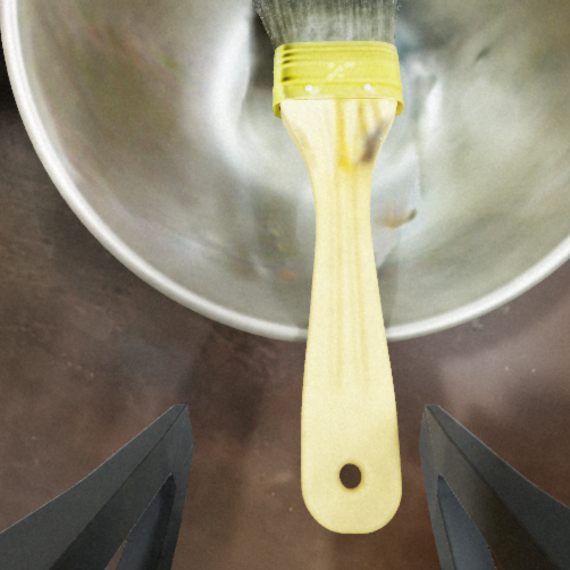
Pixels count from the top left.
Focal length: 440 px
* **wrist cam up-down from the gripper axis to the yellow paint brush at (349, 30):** up: 8.7cm
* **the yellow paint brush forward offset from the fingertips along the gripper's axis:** 10.2cm
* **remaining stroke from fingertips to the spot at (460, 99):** 11.0cm
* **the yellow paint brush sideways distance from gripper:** right: 1.5cm
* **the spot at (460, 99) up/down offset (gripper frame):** up: 6.3cm
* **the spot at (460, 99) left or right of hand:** right
